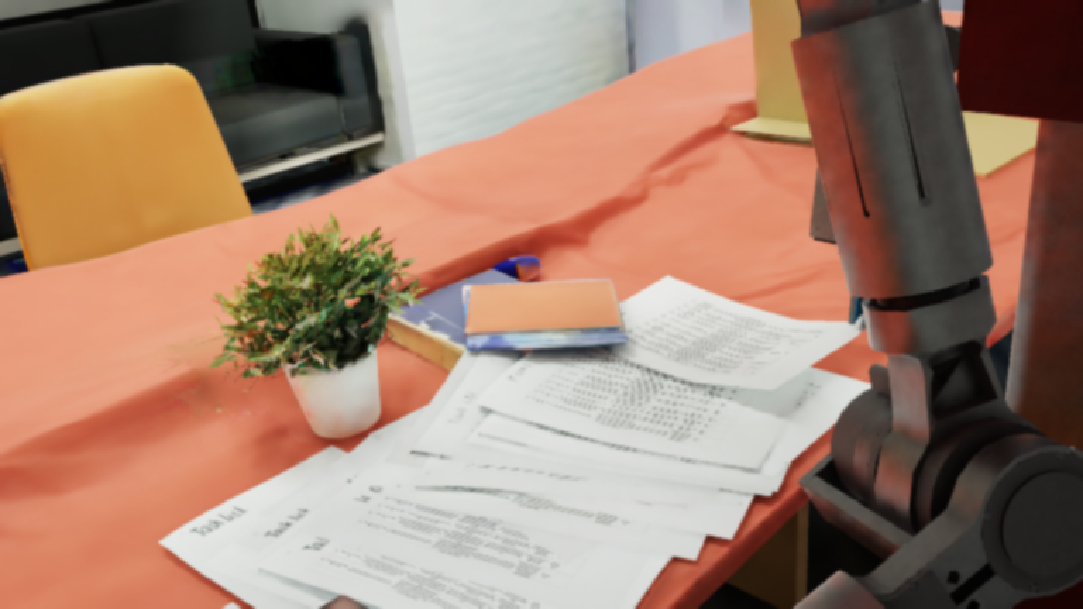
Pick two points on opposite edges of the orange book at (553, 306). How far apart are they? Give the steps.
Actual size ≈ 19.0 cm
Opposite edges: (468, 310), (616, 304)
Size in pixels = √((616 - 468)² + (310 - 304)²) = 148 px
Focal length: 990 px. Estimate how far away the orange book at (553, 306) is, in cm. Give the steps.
Distance from the camera = focal length × actual size / size in pixels = 990 × 19.0 / 148 = 127.1 cm
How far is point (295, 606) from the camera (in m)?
0.859
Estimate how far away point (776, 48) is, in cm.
203.7
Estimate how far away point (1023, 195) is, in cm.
160.7
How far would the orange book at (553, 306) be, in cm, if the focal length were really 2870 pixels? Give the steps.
Distance from the camera = focal length × actual size / size in pixels = 2870 × 19.0 / 148 = 368.4 cm
